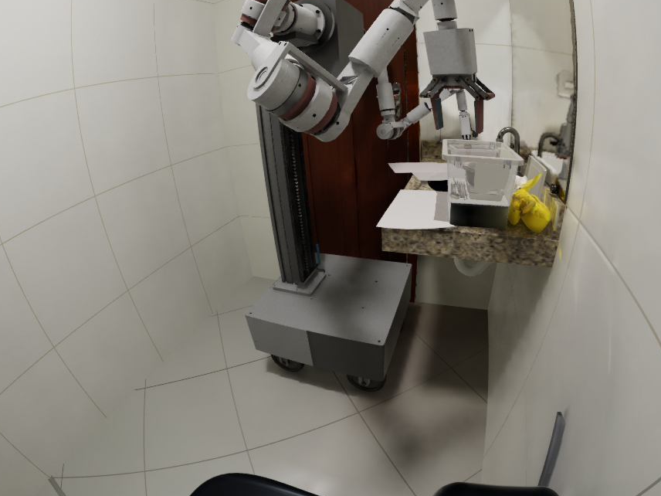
- Which one's further back, the white paper sheet located at x=412, y=166 or the wall mirror located at x=542, y=39? Reply in plain English.
- Looks like the white paper sheet.
- distance the wall mirror located at x=542, y=39 and the large clear plastic box located at x=481, y=176
I need it in cm. Reply in plain English.
- Around 47.8 cm, point to point.
- The large clear plastic box located at x=481, y=176: less than 100 cm from camera? Write 1 for yes and 0 for no.
- 1
- the depth at the yellow rubber gloves located at x=516, y=198? I need it in cm. Reply in plain English.
- About 64.9 cm from the camera.
- How much farther from the camera is the spot at x=507, y=276 than the spot at x=313, y=105? I need it in cm. Reply in plain English.
- The gap is 81.1 cm.
- Depth of the spot at x=454, y=349 from the viewer? I need it in cm. Reply in plain English.
- 141.4 cm from the camera.
